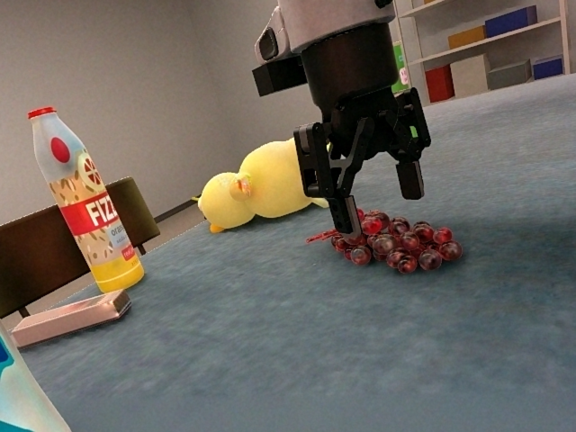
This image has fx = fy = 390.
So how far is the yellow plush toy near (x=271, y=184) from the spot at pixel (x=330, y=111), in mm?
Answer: around 239 millimeters
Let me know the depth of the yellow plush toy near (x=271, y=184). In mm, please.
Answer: around 544 millimeters
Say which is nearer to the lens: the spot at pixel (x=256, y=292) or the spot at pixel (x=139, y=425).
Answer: the spot at pixel (x=139, y=425)
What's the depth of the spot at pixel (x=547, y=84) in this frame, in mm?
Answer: around 966 millimeters
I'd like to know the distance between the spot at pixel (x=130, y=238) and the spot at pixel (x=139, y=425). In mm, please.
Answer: around 1411 millimeters
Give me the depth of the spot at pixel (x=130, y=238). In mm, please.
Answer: around 1554 millimeters
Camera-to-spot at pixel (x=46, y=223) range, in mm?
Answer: around 1353 millimeters
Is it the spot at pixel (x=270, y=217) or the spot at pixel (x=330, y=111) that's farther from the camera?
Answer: the spot at pixel (x=270, y=217)
